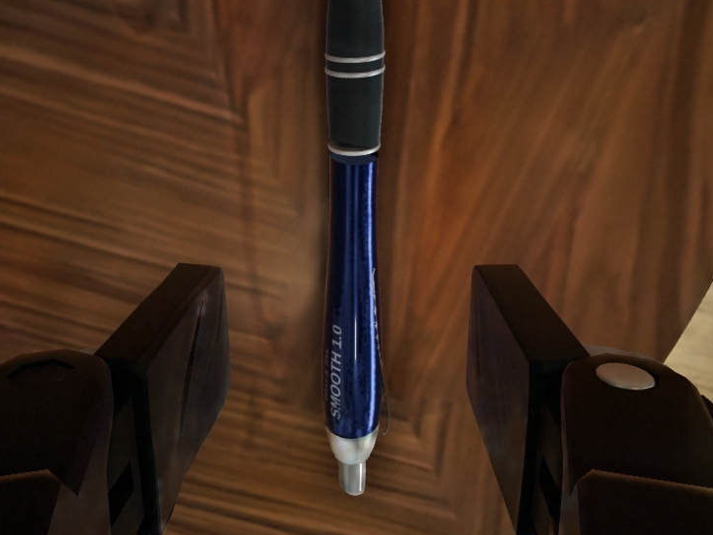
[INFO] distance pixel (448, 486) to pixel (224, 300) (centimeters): 10
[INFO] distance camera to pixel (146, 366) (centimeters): 7
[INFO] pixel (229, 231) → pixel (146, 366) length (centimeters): 9
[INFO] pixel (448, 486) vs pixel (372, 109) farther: pixel (448, 486)
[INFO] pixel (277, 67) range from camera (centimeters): 15
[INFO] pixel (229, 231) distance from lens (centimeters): 16
